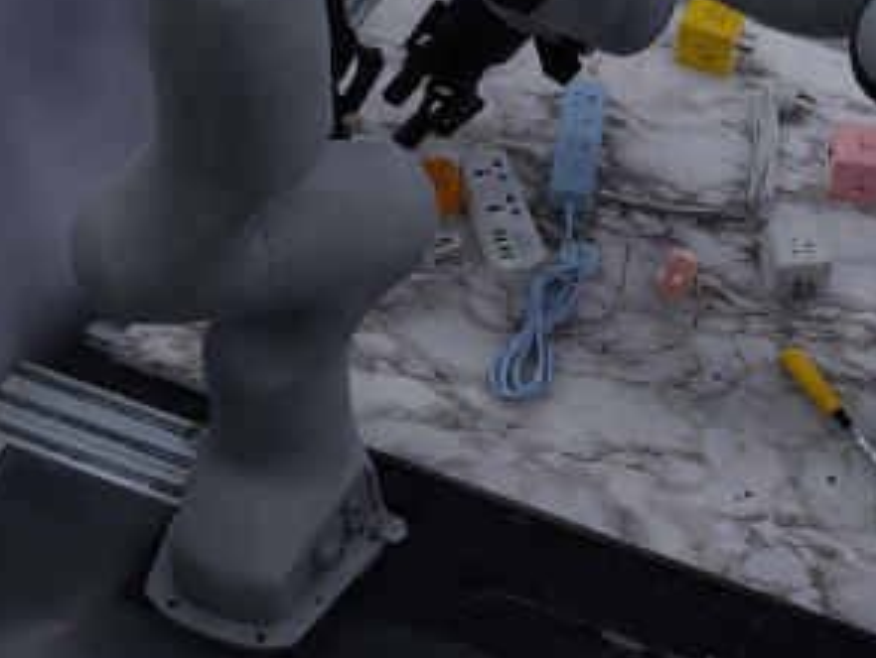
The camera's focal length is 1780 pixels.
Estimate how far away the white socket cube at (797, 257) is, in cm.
173.7
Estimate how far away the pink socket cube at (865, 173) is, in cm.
175.8
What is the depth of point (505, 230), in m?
1.712
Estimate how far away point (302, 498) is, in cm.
142.7
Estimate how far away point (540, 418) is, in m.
1.627
